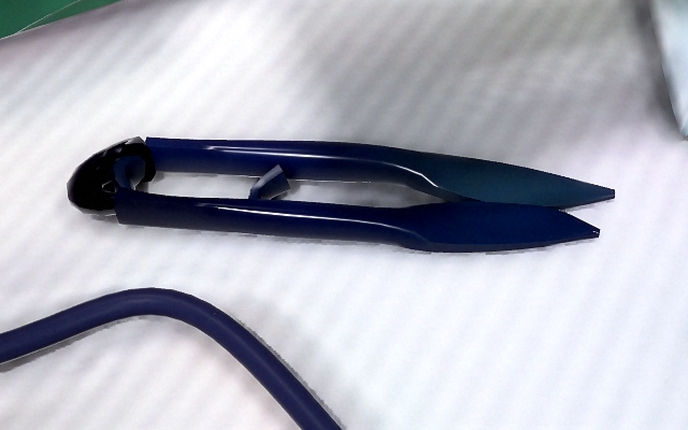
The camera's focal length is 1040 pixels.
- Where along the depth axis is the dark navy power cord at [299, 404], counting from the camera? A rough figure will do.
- 19 cm
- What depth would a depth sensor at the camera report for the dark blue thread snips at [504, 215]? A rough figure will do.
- 21 cm
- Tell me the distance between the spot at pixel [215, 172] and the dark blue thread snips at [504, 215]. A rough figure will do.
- 6 cm
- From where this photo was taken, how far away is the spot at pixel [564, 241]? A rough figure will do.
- 21 cm
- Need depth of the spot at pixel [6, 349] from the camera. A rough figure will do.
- 20 cm
